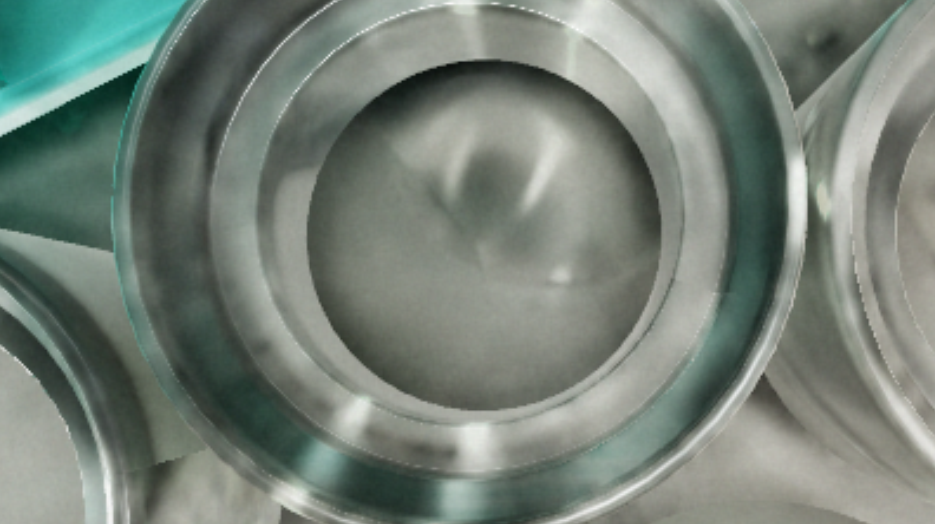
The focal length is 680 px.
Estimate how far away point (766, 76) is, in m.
0.07
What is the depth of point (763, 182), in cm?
7.6
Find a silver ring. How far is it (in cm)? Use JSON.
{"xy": [305, 67], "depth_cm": 8.2}
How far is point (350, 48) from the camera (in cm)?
8.3
